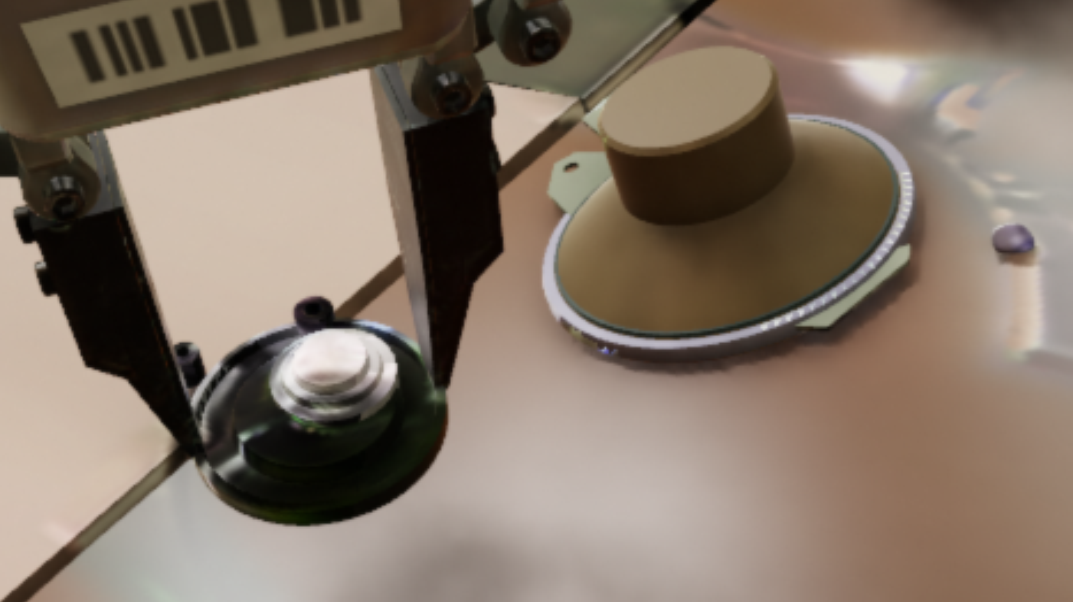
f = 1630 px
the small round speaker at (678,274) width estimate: 7.3 cm
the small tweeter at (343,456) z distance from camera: 25.8 cm
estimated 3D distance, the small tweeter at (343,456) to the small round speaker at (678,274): 7.7 cm
